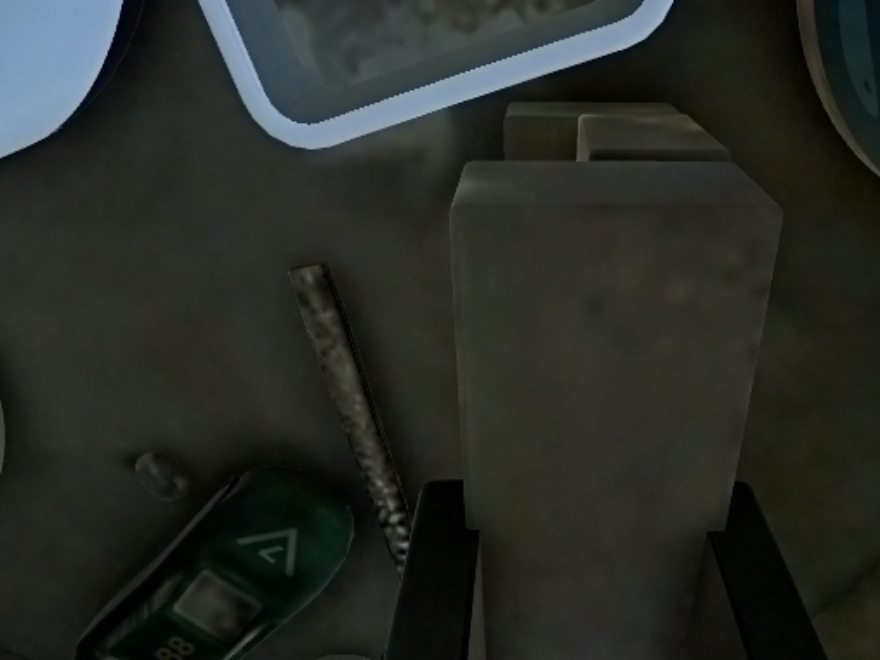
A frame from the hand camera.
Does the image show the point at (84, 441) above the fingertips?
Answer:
yep
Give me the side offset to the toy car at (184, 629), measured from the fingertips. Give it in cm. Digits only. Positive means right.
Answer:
-7.3
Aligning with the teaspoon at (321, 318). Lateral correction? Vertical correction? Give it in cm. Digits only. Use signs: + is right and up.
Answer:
[-4.1, 0.6]
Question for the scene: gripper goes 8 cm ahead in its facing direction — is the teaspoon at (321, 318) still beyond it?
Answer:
nope
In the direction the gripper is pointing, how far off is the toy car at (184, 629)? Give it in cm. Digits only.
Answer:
3.6
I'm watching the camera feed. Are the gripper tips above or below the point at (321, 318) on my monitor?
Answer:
below
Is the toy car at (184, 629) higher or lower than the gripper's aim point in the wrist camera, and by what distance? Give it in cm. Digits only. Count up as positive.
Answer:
-5.5
